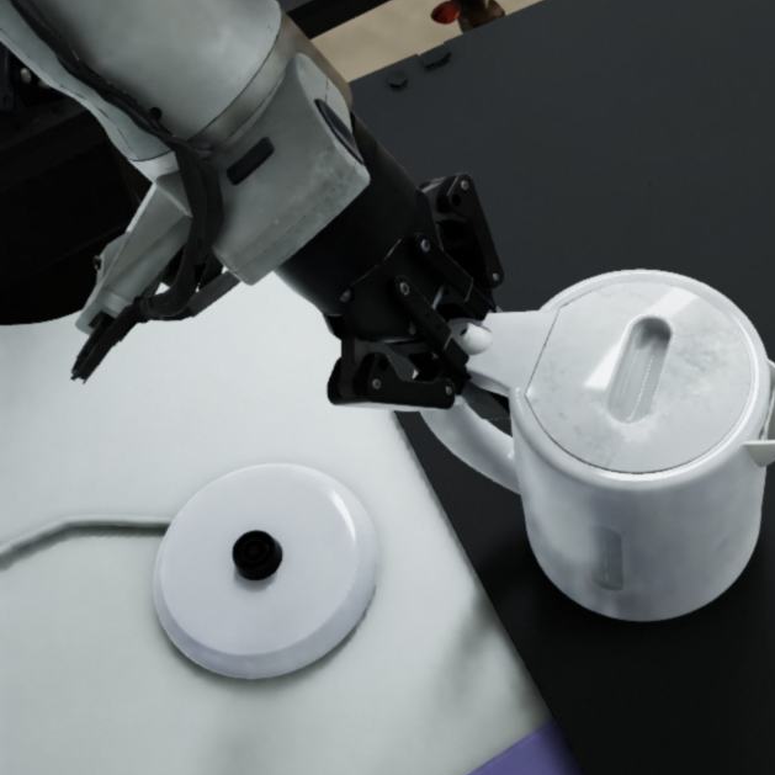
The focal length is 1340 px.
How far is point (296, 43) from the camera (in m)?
0.530
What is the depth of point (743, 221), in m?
0.873
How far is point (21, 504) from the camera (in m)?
0.851
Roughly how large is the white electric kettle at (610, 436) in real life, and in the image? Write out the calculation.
Physical span ≈ 14.5 cm
Edges: (523, 506), (752, 324)
Span in the image = √((752 − 523)² + (506 − 324)²) = 293 px
